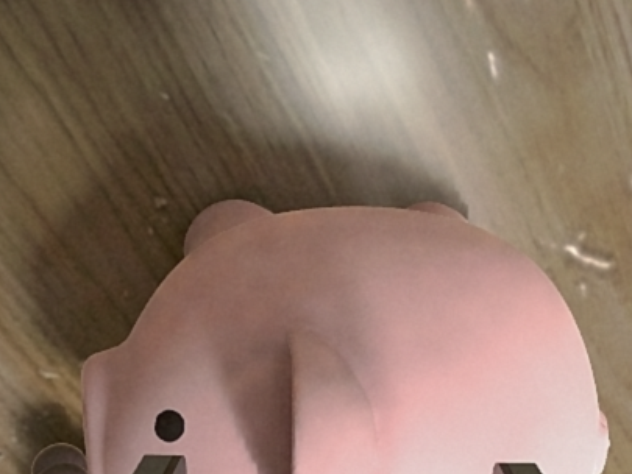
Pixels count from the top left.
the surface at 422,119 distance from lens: 0.284 meters
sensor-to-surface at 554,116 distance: 0.292 meters
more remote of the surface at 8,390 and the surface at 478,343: the surface at 8,390
